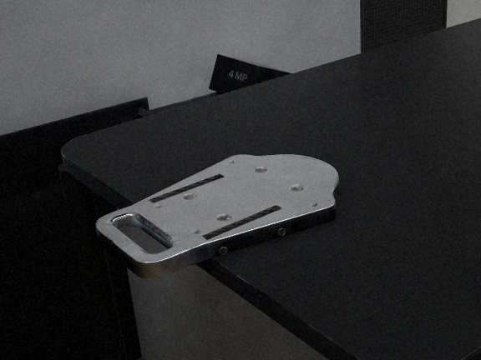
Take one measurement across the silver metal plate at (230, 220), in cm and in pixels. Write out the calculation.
Physical span: about 28.6 cm
Edge pixels: (103, 247), (336, 170)
Apparent span = sqrt((336 - 103)^2 + (247 - 170)^2) = 245 px
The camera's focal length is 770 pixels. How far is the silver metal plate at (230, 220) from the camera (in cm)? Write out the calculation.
Depth = focal length * physical span / apparent span = 770 * 28.6 / 245 = 89.9 cm
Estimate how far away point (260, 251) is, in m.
0.81
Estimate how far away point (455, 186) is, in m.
0.93
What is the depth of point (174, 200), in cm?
87.4
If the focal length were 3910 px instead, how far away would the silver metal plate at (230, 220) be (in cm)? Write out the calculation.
Depth = focal length * physical span / apparent span = 3910 * 28.6 / 245 = 456.4 cm
